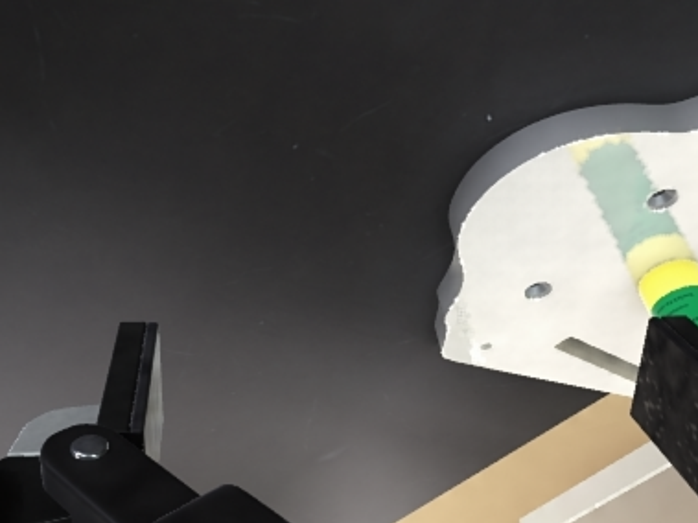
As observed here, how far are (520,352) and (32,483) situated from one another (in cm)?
38.3

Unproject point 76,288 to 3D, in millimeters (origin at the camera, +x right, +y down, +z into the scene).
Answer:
(-134, 13, 405)

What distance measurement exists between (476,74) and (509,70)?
1.3 cm

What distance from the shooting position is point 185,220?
0.382m

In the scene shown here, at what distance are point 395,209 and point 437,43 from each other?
3.49 inches

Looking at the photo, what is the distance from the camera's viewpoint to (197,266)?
40.6 cm

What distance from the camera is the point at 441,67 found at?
34.1 centimetres

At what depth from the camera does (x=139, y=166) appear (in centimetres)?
35.4

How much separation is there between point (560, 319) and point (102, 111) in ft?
0.826

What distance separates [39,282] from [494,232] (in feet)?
0.704

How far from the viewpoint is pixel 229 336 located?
45.2cm

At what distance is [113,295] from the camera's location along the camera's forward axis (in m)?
0.413

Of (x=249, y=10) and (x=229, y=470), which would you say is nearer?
(x=249, y=10)

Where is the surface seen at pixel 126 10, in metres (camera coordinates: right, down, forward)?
(-0.080, -0.090, 0.298)

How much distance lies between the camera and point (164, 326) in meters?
0.438

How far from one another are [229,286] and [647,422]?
0.285 metres

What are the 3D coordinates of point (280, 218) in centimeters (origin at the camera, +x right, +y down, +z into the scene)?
(-3.2, -2.0, 39.0)

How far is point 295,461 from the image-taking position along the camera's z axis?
56.4 cm

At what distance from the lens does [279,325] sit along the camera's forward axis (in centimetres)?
45.0
